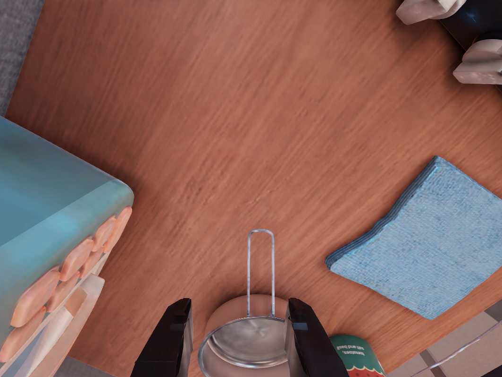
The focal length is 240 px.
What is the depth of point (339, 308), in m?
0.209
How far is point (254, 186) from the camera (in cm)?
16.8
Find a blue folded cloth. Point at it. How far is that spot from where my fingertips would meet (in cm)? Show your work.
Where the fingertips would meet: pixel (238, 313), depth: about 12.2 cm
Blue folded cloth: pixel (427, 256), depth: about 17.7 cm
Forward = object depth - fingertip depth = 17.7 - 12.2 = 5.5 cm
Right of the fingertips: about 14.1 cm
Down from the fingertips: about -1.4 cm
Distance = sqrt(forward^2 + right^2 + down^2) = sqrt(5.5^2 + 14.1^2 + (-1.4)^2) = 15.2 cm
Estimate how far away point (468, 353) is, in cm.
126.2
